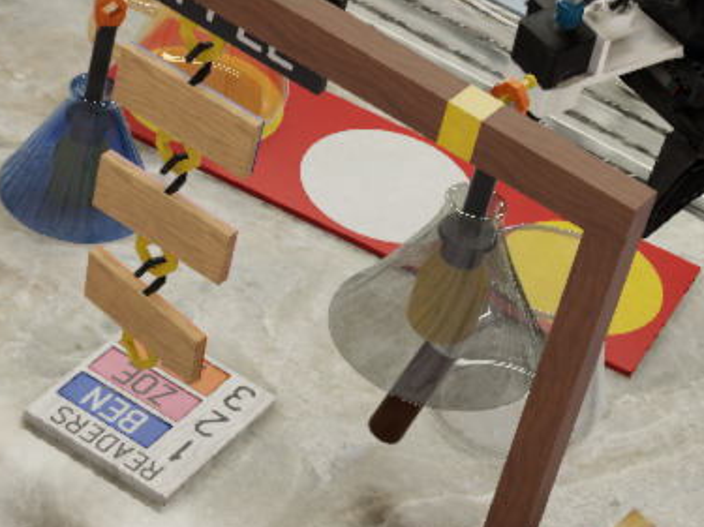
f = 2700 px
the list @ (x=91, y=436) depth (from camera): 1.47 m
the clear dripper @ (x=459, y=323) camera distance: 1.27 m
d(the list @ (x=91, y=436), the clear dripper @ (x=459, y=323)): 0.28 m
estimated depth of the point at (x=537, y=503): 1.28 m
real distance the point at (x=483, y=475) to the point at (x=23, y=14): 0.47 m
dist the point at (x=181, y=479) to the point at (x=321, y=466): 0.09 m
